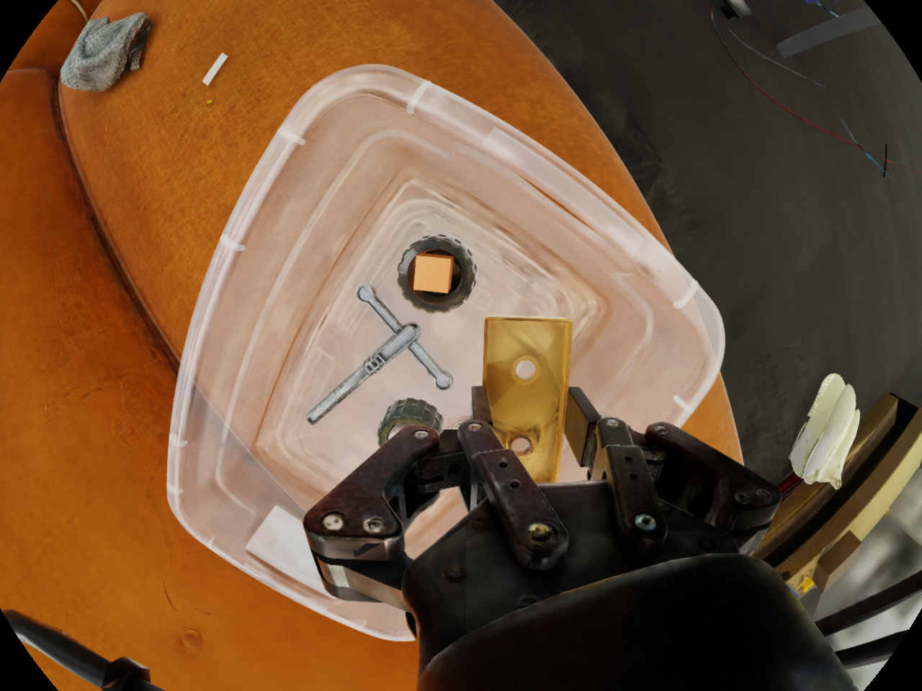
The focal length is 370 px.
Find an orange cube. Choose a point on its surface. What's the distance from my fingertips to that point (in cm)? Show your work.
Where the fingertips would meet: pixel (522, 405), depth: about 17.1 cm
Orange cube: pixel (431, 272), depth: about 25.7 cm
Forward = object depth - fingertip depth = 25.7 - 17.1 = 8.6 cm
Right of the fingertips: about -5.1 cm
Down from the fingertips: about -8.1 cm
Straight-line distance = sqrt(forward^2 + right^2 + down^2) = sqrt(8.6^2 + (-5.1)^2 + (-8.1)^2) = 12.9 cm
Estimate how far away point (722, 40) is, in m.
0.536
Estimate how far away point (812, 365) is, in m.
0.802
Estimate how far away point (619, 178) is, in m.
0.310
